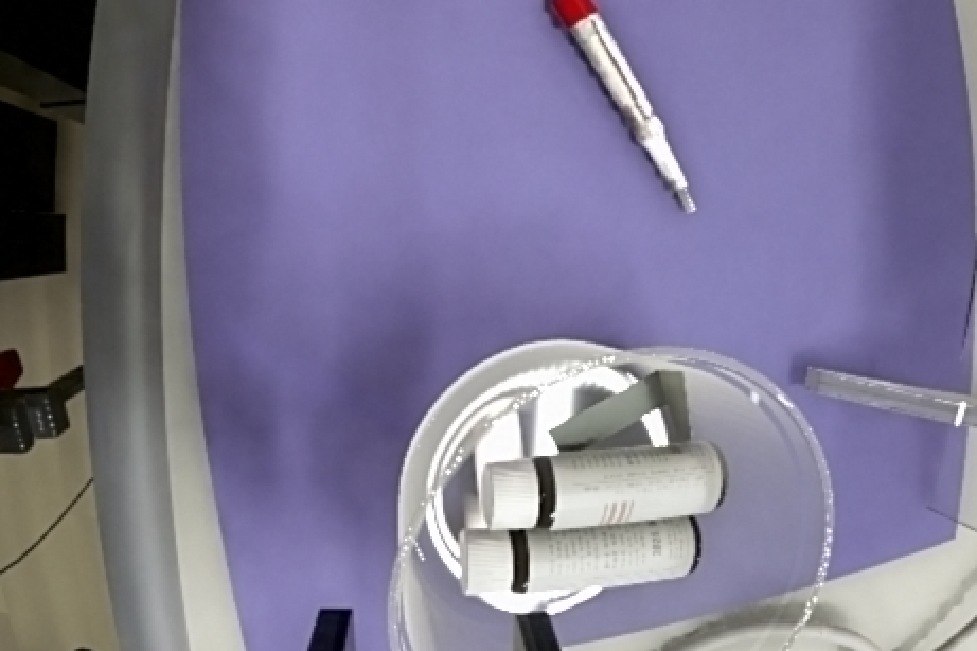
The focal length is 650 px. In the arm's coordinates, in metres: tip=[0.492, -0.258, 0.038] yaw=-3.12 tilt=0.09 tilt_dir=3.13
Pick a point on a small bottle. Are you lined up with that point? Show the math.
Small bottle: at (626, 543)
Where the gripper would land: (411, 515)
Error right in the picture ≈ 0.065 m
Error up in the picture ≈ -0.005 m
Picture right, in the arm's axes = (cos(yaw), sin(yaw)) = (cos(-3.12), sin(-3.12)) = (-1.000, -0.022)
Picture up, in the arm's axes = (-sin(yaw), cos(yaw)) = (0.022, -1.000)
Move = error right × picture right + error up × picture up = 0.065 × (-1.000, -0.022) + (-0.005) × (0.022, -1.000) = (-0.065, 0.004) m
Goal = tip + move = (0.492, -0.258) + (-0.065, 0.004) = (0.427, -0.254) m
Distance to move = √((-0.065)² + 0.004²) = 0.065 m
Lined up (within 0.02 m)? 0.065 ≥ 0.02, so no
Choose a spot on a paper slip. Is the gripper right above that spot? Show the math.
Paper slip: at (636, 397)
Where the gripper would land: (411, 515)
Error right in the picture ≈ 0.069 m
Error up in the picture ≈ 0.040 m
Picture right, in the arm's axes = (cos(yaw), sin(yaw)) = (cos(-3.12), sin(-3.12)) = (-1.000, -0.022)
Picture up, in the arm's axes = (-sin(yaw), cos(yaw)) = (0.022, -1.000)
Move = error right × picture right + error up × picture up = 0.069 × (-1.000, -0.022) + 0.040 × (0.022, -1.000) = (-0.068, -0.042) m
Goal = tip + move = (0.492, -0.258) + (-0.068, -0.042) = (0.424, -0.300) m
Distance to move = √((-0.068)² + (-0.042)²) = 0.080 m
Lined up (within 0.02 m)? 0.080 ≥ 0.02, so no
